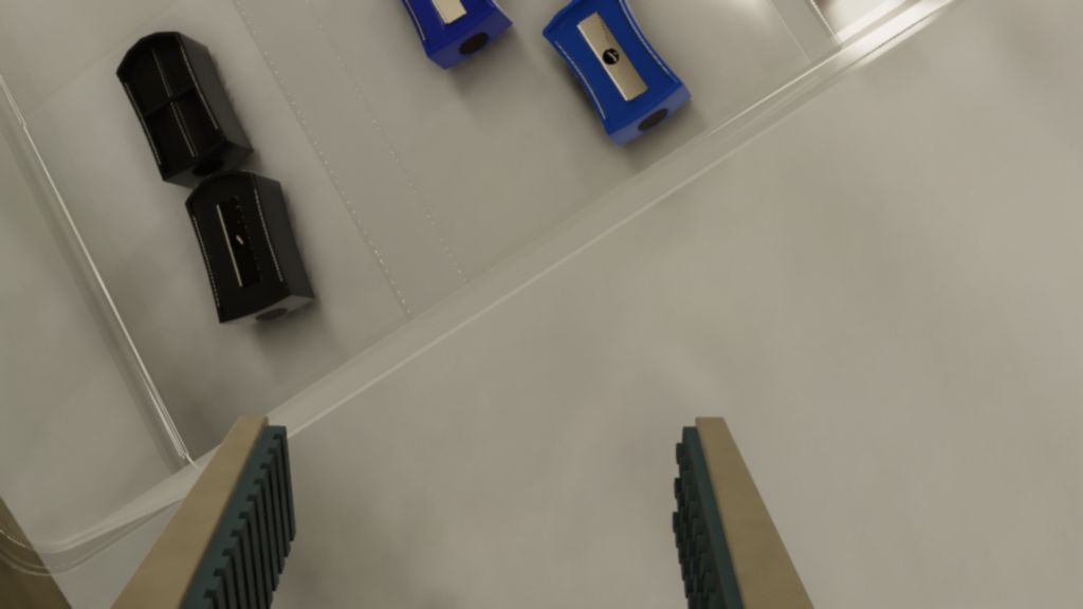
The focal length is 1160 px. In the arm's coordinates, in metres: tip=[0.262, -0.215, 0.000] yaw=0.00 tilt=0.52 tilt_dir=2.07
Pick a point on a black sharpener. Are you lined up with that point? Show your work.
Black sharpener: pixel (183, 107)
Going straight down, the gripper lands at: (605, 434)
Offset right in the picture ≈ -0.103 m
Offset up in the picture ≈ 0.080 m
Picture right, in the arm's axes = (cos(yaw), sin(yaw)) = (cos(0.00), sin(0.00)) = (1.000, 0.000)
Picture up, in the arm's axes = (-sin(yaw), cos(yaw)) = (0.000, 1.000)
Move = offset right · picture right + offset up · picture up = -0.103 · (1.000, 0.000) + 0.080 · (0.000, 1.000) = (-0.103, 0.080) m
Target = tip + move = (0.262, -0.215) + (-0.103, 0.080) = (0.159, -0.135) m
Length of the move = √((-0.103)² + 0.080²) = 0.130 m
Lined up (within 0.02 m)? 0.130 ≥ 0.02, so no
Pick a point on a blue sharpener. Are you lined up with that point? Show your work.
Blue sharpener: pixel (618, 98)
Going straight down, the gripper lands at: (605, 434)
Offset right in the picture ≈ 0.006 m
Offset up in the picture ≈ 0.075 m
Picture right, in the arm's axes = (cos(yaw), sin(yaw)) = (cos(0.00), sin(0.00)) = (1.000, 0.000)
Picture up, in the arm's axes = (-sin(yaw), cos(yaw)) = (0.000, 1.000)
Move = offset right · picture right + offset up · picture up = 0.006 · (1.000, 0.000) + 0.075 · (0.000, 1.000) = (0.006, 0.075) m
Target = tip + move = (0.262, -0.215) + (0.006, 0.075) = (0.268, -0.140) m
Length of the move = √(0.006² + 0.075²) = 0.075 m
Lined up (within 0.02 m)? 0.075 ≥ 0.02, so no
